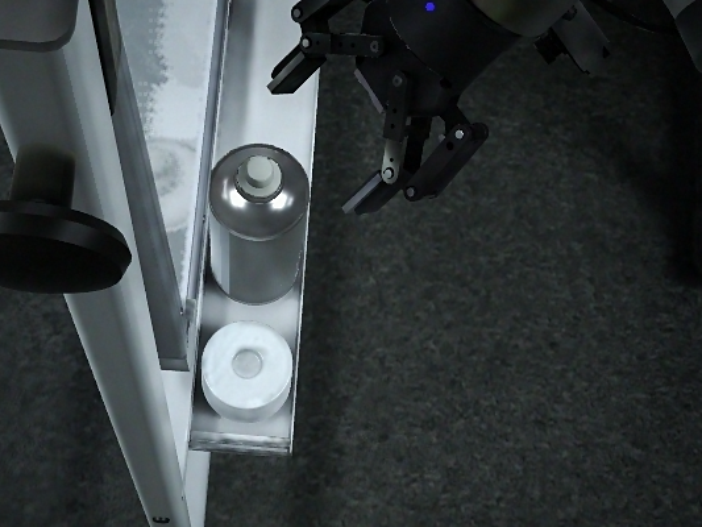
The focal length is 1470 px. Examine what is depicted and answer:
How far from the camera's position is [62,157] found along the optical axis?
394mm

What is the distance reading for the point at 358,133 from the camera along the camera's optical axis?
184.6 cm

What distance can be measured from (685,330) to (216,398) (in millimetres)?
933

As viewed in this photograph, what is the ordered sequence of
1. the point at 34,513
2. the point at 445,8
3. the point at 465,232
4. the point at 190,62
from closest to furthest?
the point at 190,62 < the point at 445,8 < the point at 34,513 < the point at 465,232

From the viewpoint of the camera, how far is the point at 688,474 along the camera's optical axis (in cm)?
173.6

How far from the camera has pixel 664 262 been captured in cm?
182.1

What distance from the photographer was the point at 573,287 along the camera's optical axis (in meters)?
1.801

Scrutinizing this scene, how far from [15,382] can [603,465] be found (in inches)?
27.40

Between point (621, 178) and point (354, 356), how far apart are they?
412 mm

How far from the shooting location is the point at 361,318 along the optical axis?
1768 millimetres

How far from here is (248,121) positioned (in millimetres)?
1119

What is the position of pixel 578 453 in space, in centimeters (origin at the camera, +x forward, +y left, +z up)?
(173.4, -26.8, -22.4)

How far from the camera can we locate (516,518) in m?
1.703

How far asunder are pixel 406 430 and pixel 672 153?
0.500 meters

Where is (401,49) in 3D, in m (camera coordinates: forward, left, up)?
(0.885, -0.030, 0.129)

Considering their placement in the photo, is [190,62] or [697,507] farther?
[697,507]

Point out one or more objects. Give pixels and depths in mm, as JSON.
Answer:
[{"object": "white tape roll", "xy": [240, 352], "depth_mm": 1016}]

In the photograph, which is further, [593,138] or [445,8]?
[593,138]
